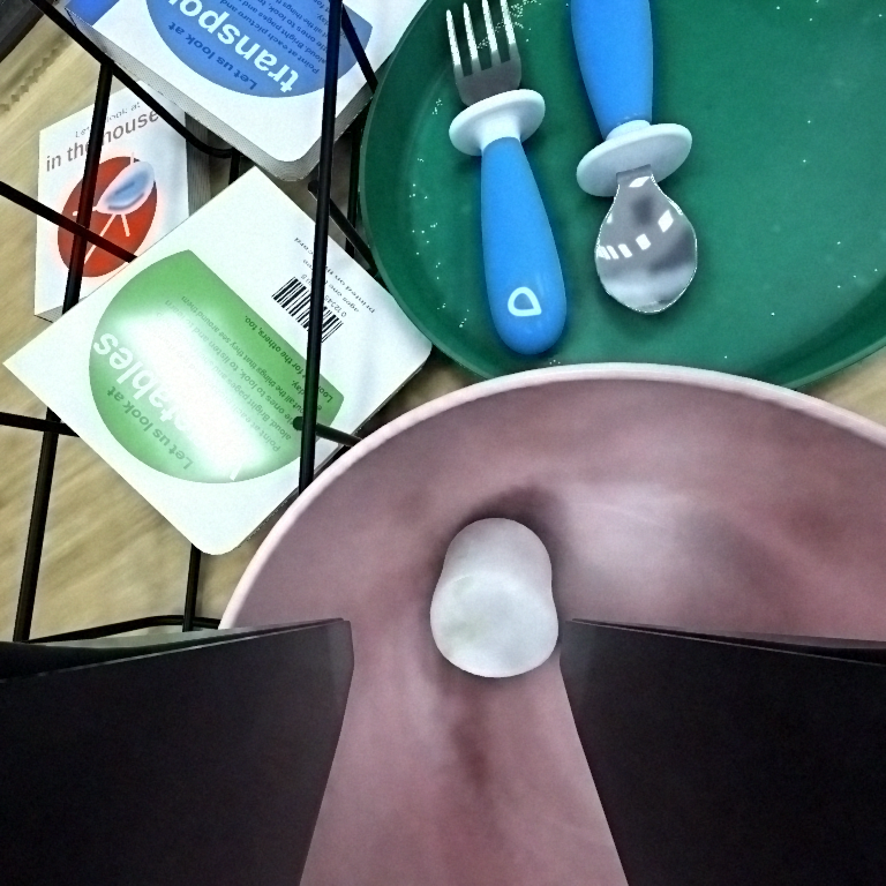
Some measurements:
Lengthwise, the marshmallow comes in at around 1.6 inches.
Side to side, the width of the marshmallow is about 1.1 inches.
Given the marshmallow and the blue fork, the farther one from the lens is the blue fork.
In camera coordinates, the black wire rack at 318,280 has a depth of 4.9 inches.
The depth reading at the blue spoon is 5.7 inches.
